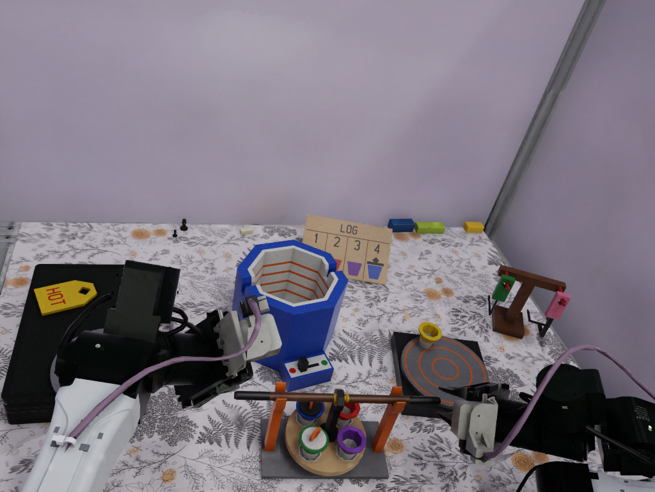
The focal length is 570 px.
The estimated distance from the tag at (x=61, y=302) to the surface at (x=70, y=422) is 58.0 cm.
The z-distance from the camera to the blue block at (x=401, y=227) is 143.0 cm.
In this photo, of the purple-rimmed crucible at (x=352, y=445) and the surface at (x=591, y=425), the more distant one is the purple-rimmed crucible at (x=352, y=445).
